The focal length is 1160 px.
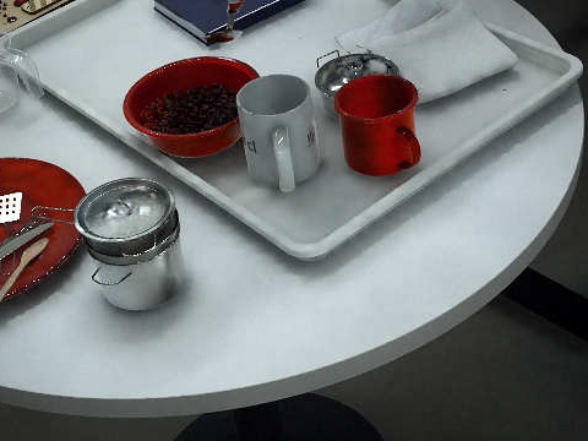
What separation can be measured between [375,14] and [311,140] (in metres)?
0.349

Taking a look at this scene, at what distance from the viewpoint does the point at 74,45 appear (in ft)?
5.148

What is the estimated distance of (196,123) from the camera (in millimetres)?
1360

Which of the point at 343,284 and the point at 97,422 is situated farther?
the point at 97,422

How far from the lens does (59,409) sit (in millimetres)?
1098

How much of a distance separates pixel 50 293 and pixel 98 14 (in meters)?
0.565

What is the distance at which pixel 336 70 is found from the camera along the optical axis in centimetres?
136.6

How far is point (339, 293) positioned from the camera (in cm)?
114.8

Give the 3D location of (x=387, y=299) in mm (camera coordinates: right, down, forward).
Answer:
(91, 77, 1135)

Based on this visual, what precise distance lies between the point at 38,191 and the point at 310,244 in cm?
34.5

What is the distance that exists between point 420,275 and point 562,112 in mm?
312

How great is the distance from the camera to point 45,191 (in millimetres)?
1308

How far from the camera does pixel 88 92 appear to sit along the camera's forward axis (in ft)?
4.844

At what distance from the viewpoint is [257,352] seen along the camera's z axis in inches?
43.28

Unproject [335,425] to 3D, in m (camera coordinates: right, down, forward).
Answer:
(0.069, 0.343, 1.946)

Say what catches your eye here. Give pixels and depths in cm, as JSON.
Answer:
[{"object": "red bowl", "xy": [228, 74], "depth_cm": 138.7}, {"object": "white mug", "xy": [290, 116], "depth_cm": 122.2}, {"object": "steel canister", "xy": [165, 281], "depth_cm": 114.6}, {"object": "red mug", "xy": [371, 142], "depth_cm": 123.9}]

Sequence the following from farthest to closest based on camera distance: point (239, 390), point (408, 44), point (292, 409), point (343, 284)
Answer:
point (292, 409), point (408, 44), point (343, 284), point (239, 390)
